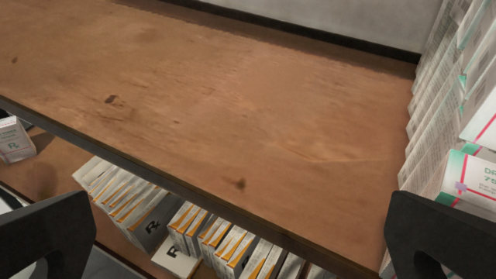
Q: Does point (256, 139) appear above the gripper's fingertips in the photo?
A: yes
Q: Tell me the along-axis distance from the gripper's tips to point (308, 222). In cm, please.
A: 14
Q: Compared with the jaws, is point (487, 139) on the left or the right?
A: right
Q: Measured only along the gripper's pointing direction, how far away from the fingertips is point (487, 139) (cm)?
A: 8
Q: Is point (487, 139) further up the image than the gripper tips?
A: yes
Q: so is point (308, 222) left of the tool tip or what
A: no
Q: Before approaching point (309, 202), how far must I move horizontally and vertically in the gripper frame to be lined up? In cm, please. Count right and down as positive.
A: 5, 11
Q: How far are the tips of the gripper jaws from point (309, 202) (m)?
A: 0.20
